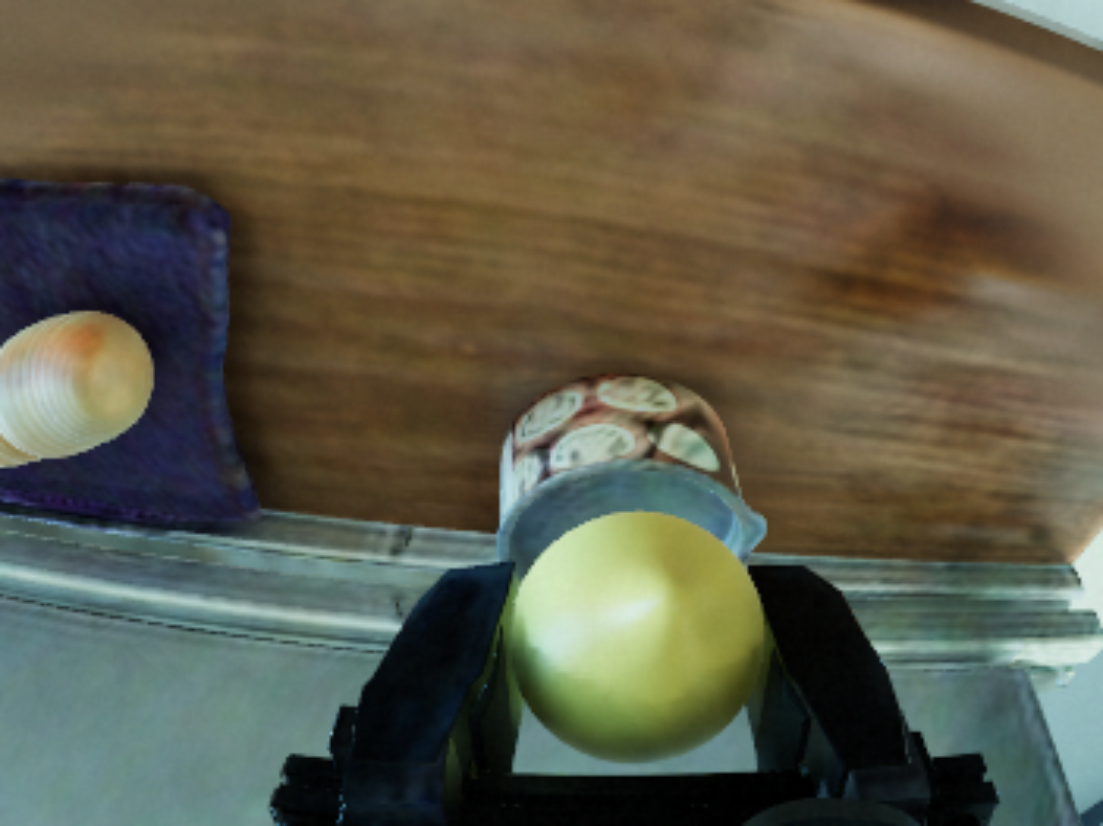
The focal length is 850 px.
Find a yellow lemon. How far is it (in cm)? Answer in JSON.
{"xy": [670, 670], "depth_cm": 10.9}
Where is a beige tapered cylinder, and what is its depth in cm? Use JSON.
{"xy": [10, 403], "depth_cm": 15.5}
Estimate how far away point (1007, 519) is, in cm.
27.8
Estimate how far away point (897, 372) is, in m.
0.225
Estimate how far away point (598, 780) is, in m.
0.106
